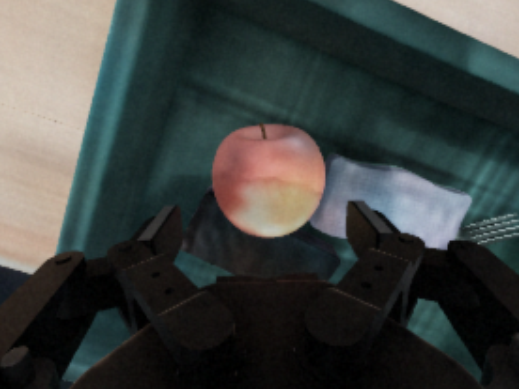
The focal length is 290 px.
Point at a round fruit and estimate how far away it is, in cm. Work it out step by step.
Pixel: (277, 158)
Edges: (212, 179), (325, 179)
Span in the image = 325 − 212 = 113 px
Actual span ≈ 6.8 cm
Distance = focal length × actual span / span in the image = 290 × 6.8 / 113 = 17.5 cm
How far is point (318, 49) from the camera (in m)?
0.201
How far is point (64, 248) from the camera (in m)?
0.163
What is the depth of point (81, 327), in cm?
9.4
